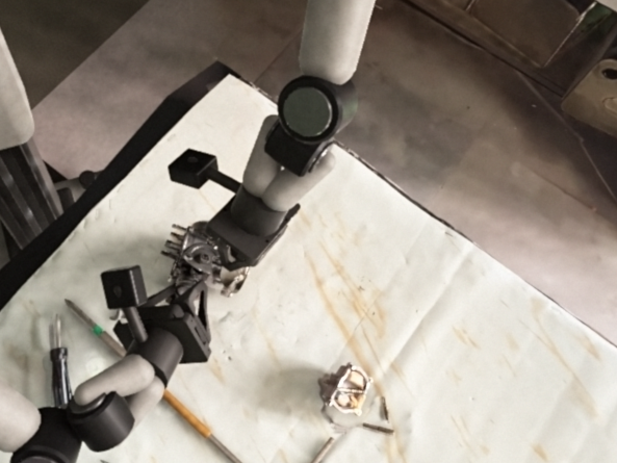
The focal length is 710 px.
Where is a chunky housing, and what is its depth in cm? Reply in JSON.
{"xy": [354, 380], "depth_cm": 86.3}
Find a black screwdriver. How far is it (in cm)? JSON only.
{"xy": [59, 360], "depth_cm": 86.4}
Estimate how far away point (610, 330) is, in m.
1.793
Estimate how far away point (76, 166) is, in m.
1.877
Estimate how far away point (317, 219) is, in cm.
98.7
